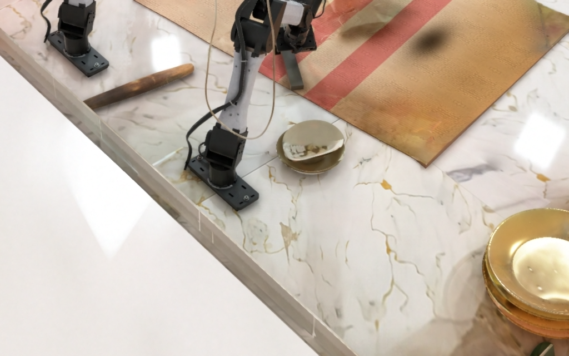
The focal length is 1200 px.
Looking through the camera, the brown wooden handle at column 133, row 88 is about 10.1 feet away.
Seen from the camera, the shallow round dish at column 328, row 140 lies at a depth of 9.6 feet.
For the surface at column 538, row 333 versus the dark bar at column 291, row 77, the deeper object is the dark bar at column 291, row 77.
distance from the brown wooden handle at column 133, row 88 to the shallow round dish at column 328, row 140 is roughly 1.7 feet
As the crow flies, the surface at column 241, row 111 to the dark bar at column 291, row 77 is 1.3 feet.
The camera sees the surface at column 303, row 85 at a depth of 10.2 feet.
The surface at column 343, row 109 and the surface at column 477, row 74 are 1.3 feet apart.
